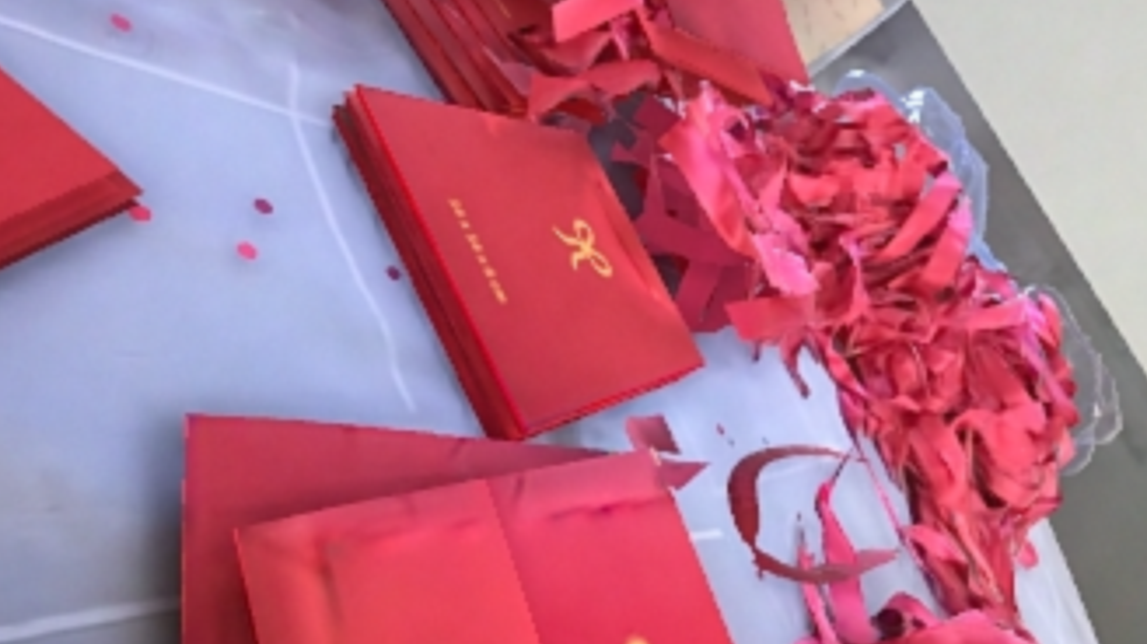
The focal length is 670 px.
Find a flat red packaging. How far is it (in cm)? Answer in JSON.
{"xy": [592, 341], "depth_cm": 27.4}
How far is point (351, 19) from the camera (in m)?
0.29
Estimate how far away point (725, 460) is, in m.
0.35
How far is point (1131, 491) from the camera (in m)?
0.97
